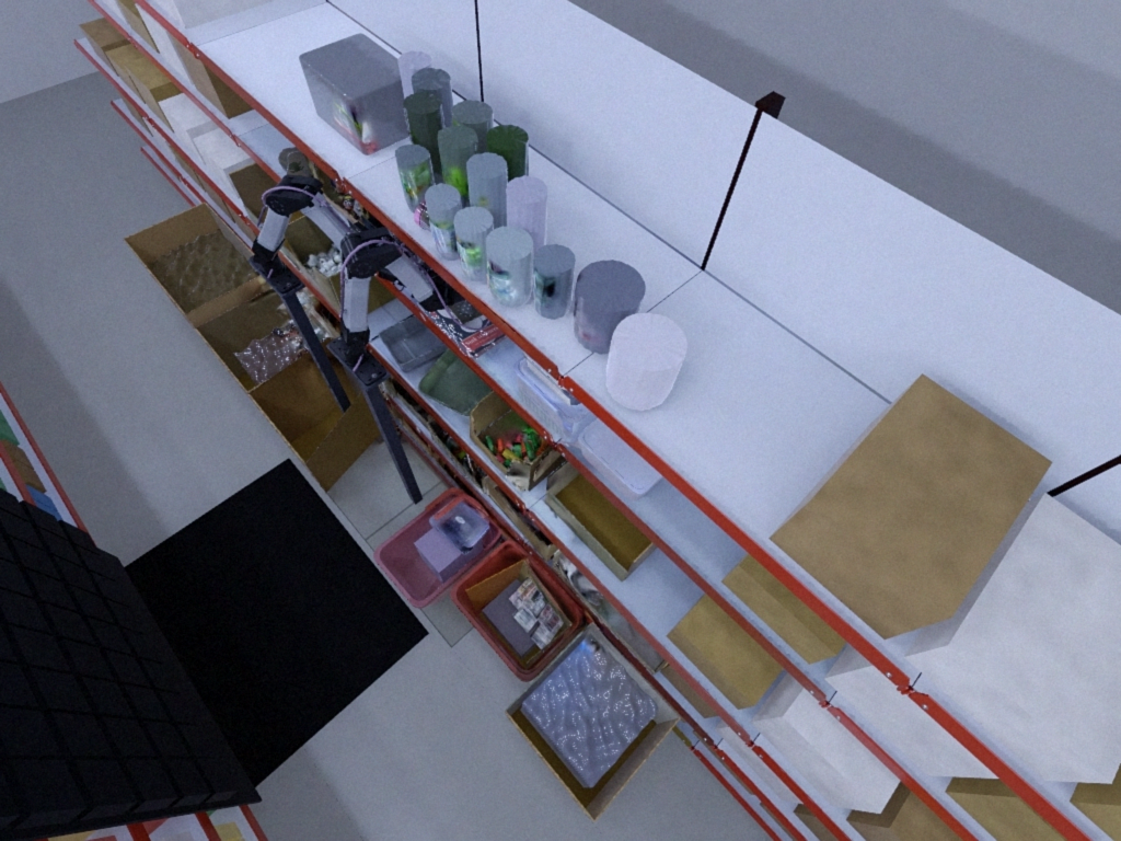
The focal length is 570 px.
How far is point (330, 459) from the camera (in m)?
2.41
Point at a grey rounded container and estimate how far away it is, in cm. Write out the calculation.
Location: (363, 112)
Opposite edges: (341, 39), (378, 151)
Apparent size = √((378 − 341)² + (151 − 39)²) = 118 px
True size ≈ 33.1 cm
Distance = focal length × true size / apparent size = 570 × 33.1 / 118 = 159.9 cm
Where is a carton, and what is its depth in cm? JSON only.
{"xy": [205, 311], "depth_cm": 251.0}
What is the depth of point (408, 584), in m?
2.36
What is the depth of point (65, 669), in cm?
144.3
